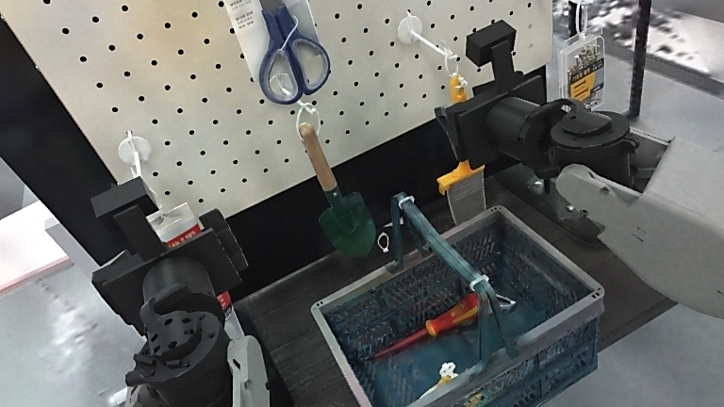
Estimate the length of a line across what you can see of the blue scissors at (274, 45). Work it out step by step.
Actual size: about 7.5 cm
Edges: (244, 57), (316, 30)
Size in pixels = sqrt((316 - 244)^2 + (57 - 30)^2) = 77 px
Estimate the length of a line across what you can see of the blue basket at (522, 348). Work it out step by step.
Actual size: about 33.5 cm
Edges: (320, 299), (602, 299)
Size in pixels = 602 - 320 = 282 px
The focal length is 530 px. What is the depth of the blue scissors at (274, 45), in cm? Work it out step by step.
Depth = focal length * actual size / size in pixels = 530 * 7.5 / 77 = 51.6 cm
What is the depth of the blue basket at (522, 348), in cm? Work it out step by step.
Depth = focal length * actual size / size in pixels = 530 * 33.5 / 282 = 63.0 cm
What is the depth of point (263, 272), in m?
0.91
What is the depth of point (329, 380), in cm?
76.9
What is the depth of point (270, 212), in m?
0.84
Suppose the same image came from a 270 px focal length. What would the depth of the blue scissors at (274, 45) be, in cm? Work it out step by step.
Depth = focal length * actual size / size in pixels = 270 * 7.5 / 77 = 26.3 cm
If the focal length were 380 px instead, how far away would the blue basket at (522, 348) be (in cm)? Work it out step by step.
Depth = focal length * actual size / size in pixels = 380 * 33.5 / 282 = 45.1 cm
